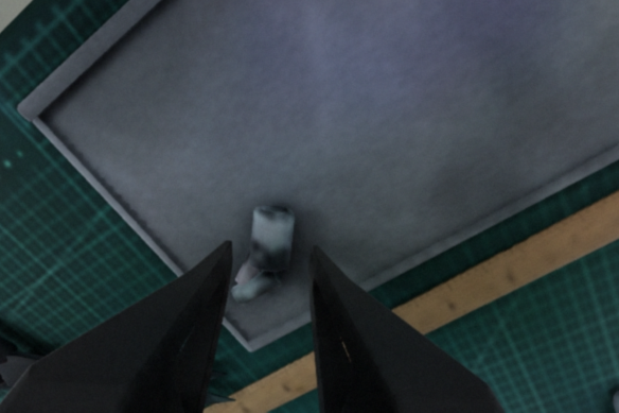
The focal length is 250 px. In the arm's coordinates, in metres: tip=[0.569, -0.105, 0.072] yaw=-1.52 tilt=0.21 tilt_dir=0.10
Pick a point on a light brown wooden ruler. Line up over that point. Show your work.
Light brown wooden ruler: pixel (550, 251)
Going straight down, the gripper lands at: (272, 241)
Gap right in the picture: about 0.143 m
Gap up in the picture: about 0.004 m
Picture right, in the arm's axes = (cos(yaw), sin(yaw)) = (cos(-1.52), sin(-1.52)) = (0.051, -0.999)
Picture up, in the arm's axes = (-sin(yaw), cos(yaw)) = (0.999, 0.051)
Move = gap right * picture right + gap up * picture up = 0.143 * (0.051, -0.999) + 0.004 * (0.999, 0.051) = (0.011, -0.143) m
Goal = tip + move = (0.569, -0.105) + (0.011, -0.143) = (0.580, -0.248) m
Length of the move = sqrt(0.011^2 + (-0.143)^2) = 0.143 m
Lined up before the move (within 0.02 m)? 0.143 >= 0.02, so no
